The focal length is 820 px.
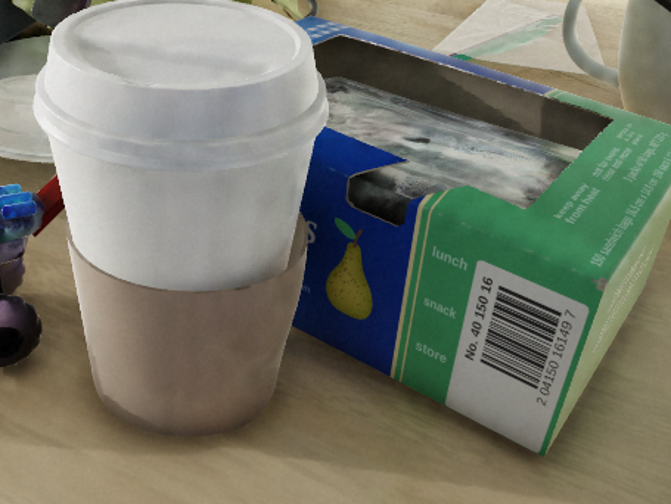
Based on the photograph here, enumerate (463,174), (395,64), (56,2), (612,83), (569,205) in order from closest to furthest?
(569,205) < (463,174) < (56,2) < (395,64) < (612,83)

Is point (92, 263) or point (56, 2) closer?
point (92, 263)

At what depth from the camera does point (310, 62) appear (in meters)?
0.233

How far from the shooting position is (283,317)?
10.48 inches

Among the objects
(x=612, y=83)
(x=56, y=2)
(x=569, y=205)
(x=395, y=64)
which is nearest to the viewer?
(x=569, y=205)

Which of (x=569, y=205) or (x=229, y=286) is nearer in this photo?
(x=229, y=286)

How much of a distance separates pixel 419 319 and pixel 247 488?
0.081 m

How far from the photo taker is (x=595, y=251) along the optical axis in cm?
25.4

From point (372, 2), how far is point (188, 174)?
1.698 feet

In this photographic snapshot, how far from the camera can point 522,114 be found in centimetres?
37.3

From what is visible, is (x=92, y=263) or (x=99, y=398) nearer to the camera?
(x=92, y=263)

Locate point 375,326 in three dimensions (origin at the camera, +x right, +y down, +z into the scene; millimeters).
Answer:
(14, 27, 306)

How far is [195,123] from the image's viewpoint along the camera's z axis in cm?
20.9

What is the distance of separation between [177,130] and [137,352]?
0.083 metres

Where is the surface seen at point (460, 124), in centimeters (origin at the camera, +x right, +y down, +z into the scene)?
(5.4, -5.5, 35.7)

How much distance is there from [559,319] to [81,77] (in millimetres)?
157

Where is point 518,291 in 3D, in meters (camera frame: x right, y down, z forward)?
(0.057, 0.012, 0.261)

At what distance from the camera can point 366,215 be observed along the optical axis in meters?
0.283

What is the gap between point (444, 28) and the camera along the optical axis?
2.132 feet

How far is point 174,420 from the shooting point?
27.7 cm

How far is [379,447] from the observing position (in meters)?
0.289

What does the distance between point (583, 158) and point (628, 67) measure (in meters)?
0.231

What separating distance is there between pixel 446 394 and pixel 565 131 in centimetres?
13.6
